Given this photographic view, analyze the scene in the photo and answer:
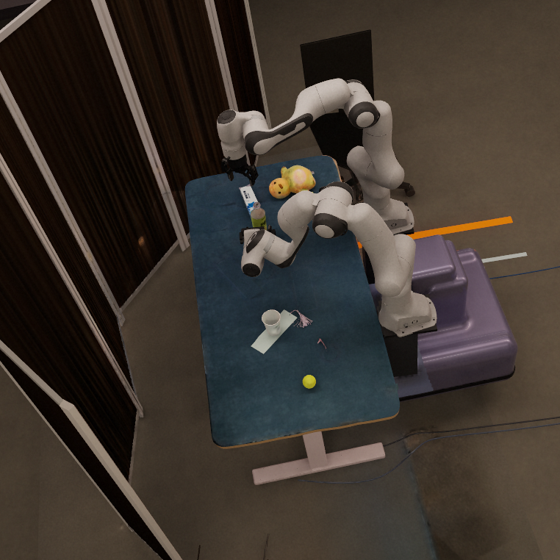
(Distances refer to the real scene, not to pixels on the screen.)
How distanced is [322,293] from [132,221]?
3.965ft

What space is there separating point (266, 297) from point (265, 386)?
1.381 ft

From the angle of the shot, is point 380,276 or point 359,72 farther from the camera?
point 359,72

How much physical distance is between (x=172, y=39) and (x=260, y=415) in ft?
5.88

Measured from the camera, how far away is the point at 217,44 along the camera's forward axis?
3864mm

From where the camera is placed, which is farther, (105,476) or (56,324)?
(56,324)

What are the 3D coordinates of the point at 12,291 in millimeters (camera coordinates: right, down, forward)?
(-855, 36, 2546)

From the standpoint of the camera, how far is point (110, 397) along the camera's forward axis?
134.48 inches

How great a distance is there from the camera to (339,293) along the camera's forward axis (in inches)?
127.52

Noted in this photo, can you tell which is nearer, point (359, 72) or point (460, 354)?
point (460, 354)

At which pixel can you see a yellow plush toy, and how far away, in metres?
[284,184], 3.551 metres

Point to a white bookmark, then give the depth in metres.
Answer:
[260, 342], 3.144 metres

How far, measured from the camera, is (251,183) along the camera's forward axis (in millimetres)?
3070

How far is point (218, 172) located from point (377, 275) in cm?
181.2

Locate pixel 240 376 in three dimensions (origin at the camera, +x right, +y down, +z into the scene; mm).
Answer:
(-151, 372, 3062)

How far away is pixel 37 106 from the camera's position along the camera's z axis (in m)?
3.16

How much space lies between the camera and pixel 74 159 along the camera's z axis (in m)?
3.45

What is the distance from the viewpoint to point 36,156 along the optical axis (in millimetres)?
3229

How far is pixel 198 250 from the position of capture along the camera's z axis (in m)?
3.48
